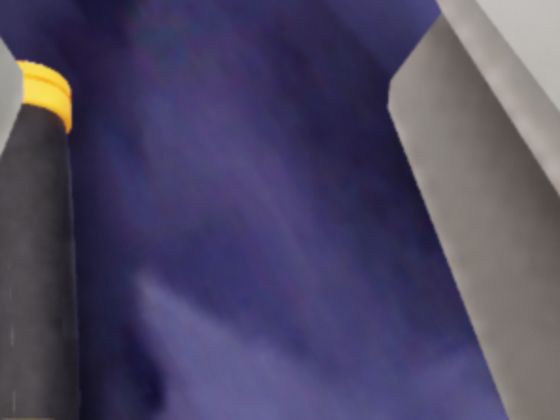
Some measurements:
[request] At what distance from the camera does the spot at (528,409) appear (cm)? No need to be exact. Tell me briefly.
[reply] Somewhere near 8 cm.
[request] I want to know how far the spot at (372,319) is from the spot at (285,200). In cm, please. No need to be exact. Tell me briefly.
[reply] Close to 2 cm.
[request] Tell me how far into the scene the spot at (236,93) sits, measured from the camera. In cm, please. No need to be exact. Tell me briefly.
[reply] 18 cm.
